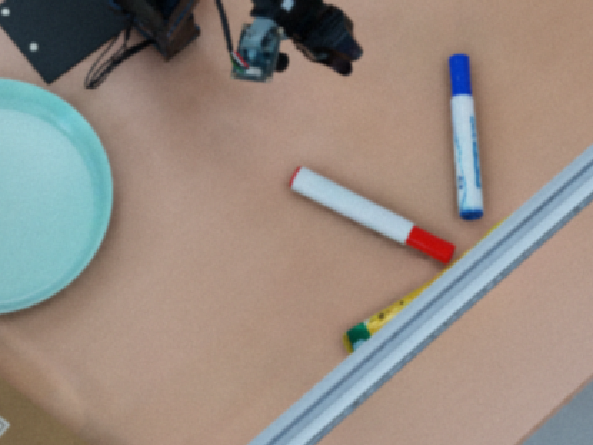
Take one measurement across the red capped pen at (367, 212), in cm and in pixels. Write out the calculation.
True span ≈ 9.4 cm
Endpoints: (293, 175), (408, 233)
Apparent span = √((408 - 293)² + (233 - 175)²) = 129 px
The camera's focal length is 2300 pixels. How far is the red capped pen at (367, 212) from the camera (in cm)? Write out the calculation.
Distance = focal length × true span / apparent span = 2300 × 9.4 / 129 = 167.6 cm
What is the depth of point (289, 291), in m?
1.670
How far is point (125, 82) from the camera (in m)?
1.717
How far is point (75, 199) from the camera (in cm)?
168.1
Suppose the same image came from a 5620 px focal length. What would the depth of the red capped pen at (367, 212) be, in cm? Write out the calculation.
Distance = focal length × true span / apparent span = 5620 × 9.4 / 129 = 409.5 cm
